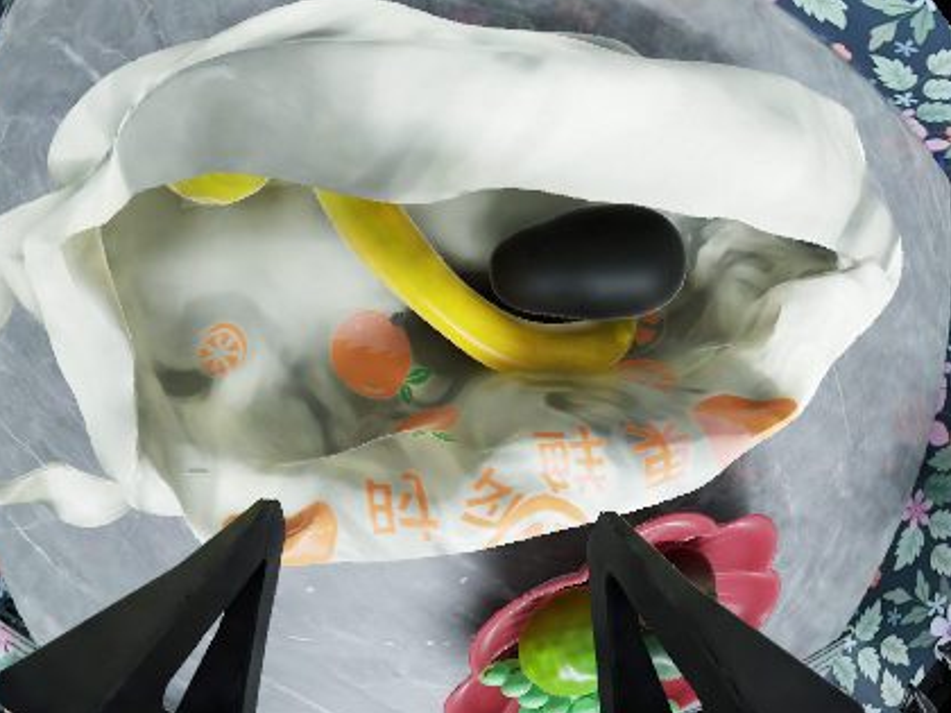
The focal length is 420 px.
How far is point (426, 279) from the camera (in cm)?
16.9
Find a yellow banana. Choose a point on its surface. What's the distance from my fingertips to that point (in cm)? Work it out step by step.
Where the fingertips would meet: pixel (433, 531), depth ≈ 9.6 cm
Yellow banana: pixel (413, 263), depth ≈ 16.8 cm
Ahead = object depth - fingertip depth = 16.8 - 9.6 = 7.2 cm
Right of the fingertips ≈ -1.0 cm
Down from the fingertips ≈ -8.2 cm
Straight-line distance = sqrt(ahead^2 + right^2 + down^2) = sqrt(7.2^2 + (-1.0)^2 + (-8.2)^2) = 11.0 cm
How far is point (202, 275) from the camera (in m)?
0.19
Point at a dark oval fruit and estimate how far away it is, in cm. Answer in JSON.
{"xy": [576, 270], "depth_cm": 15.6}
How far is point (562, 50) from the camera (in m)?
0.09
